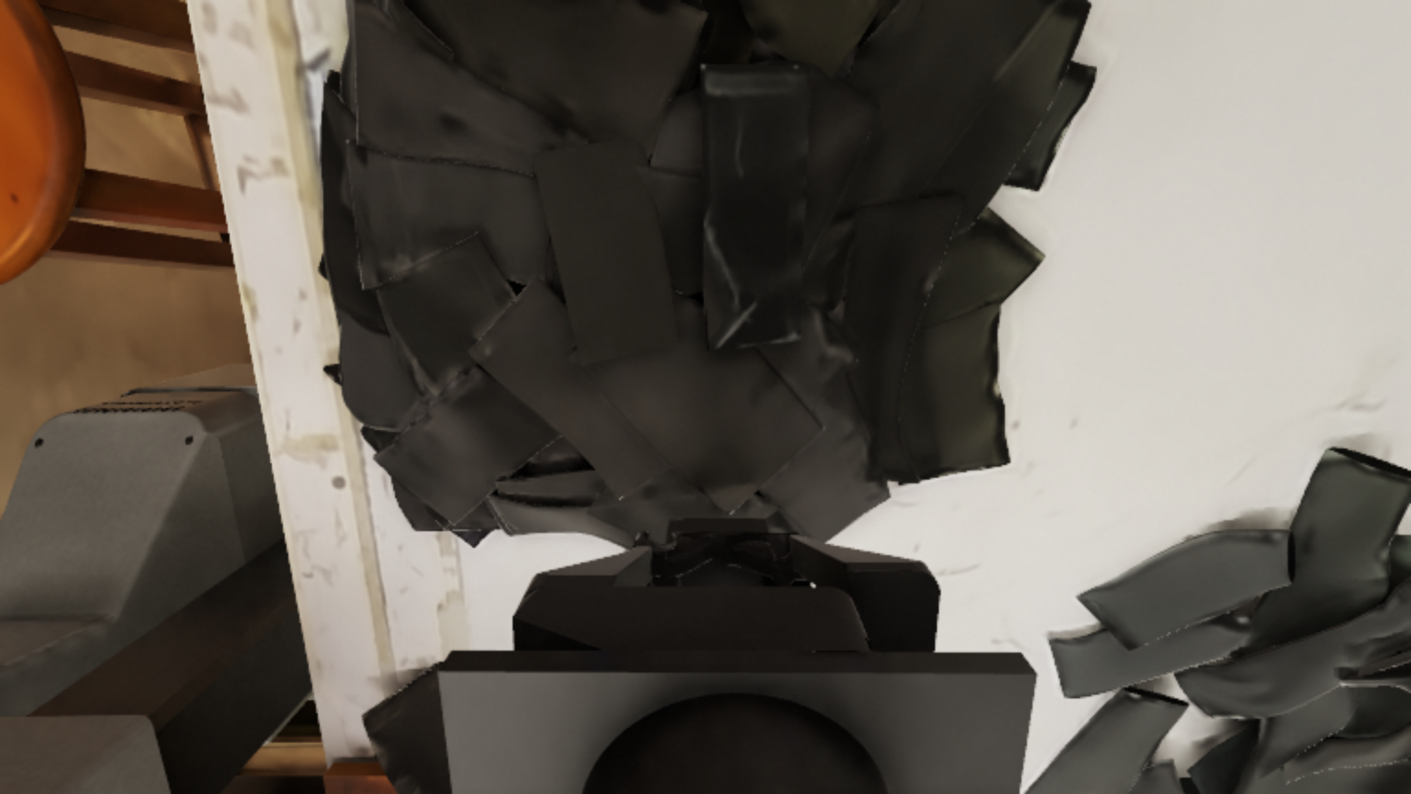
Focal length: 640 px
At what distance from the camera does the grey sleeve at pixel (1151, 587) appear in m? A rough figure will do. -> About 0.37 metres
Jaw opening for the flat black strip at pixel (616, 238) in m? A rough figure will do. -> About 0.04 metres
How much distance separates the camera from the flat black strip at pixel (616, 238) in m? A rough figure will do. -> About 0.26 metres
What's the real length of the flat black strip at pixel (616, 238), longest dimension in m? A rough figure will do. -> About 0.09 metres
